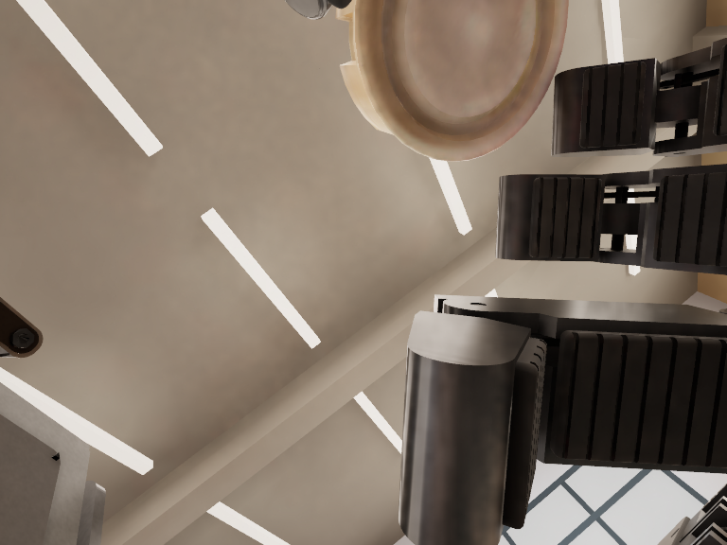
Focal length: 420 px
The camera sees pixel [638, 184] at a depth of 110 mm.
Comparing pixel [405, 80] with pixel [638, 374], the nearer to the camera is pixel [638, 374].
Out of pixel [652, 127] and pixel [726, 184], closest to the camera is pixel [726, 184].
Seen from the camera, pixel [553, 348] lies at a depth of 78 mm.
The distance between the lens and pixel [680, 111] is 112 mm.
